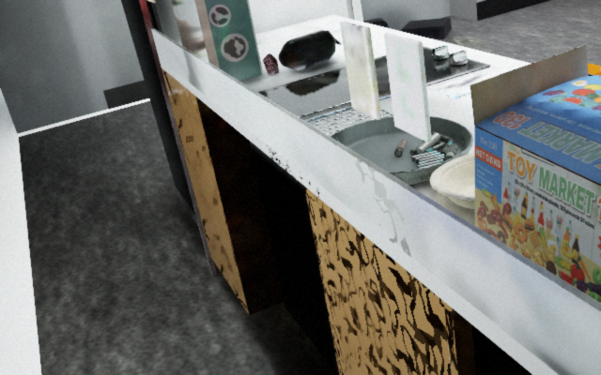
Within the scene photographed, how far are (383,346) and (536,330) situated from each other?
450mm

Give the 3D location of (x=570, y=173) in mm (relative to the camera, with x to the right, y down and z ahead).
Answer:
(267, -13, 672)

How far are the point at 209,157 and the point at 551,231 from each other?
1.360m

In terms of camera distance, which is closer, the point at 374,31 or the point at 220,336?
the point at 374,31

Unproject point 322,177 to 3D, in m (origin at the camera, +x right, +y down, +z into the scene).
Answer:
(0.036, -0.016, 1.105)

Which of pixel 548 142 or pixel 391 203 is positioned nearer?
pixel 548 142

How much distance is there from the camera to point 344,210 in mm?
1059

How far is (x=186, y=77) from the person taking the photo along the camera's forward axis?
6.273 feet

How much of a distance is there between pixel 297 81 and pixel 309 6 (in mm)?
860

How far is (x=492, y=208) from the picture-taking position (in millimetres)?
834

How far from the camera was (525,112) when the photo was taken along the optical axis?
2.666 ft

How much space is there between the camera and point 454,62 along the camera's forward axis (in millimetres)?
1589

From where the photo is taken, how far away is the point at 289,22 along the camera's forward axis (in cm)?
246.6

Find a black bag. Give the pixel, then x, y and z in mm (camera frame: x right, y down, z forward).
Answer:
(316, 49), at (43, -365, 1792)

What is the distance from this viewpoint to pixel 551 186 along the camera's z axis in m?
0.705

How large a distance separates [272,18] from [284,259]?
3.158 feet

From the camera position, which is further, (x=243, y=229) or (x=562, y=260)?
(x=243, y=229)

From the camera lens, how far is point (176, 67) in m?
2.015
